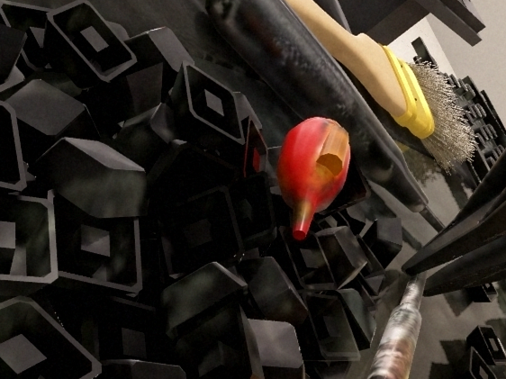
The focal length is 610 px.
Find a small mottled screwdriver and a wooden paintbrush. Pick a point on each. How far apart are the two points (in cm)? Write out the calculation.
Small mottled screwdriver: pixel (402, 327), depth ≈ 19.2 cm
Wooden paintbrush: pixel (411, 103), depth ≈ 32.5 cm
Gap across the image ≈ 11.6 cm
Depth gap = 32.5 − 19.2 = 13.3 cm
Total distance = √(gap across the image² + depth gap²) = √(11.6² + 13.3²) = 17.6 cm
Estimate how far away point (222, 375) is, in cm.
11.5
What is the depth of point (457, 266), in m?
0.236
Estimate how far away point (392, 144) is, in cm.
25.0
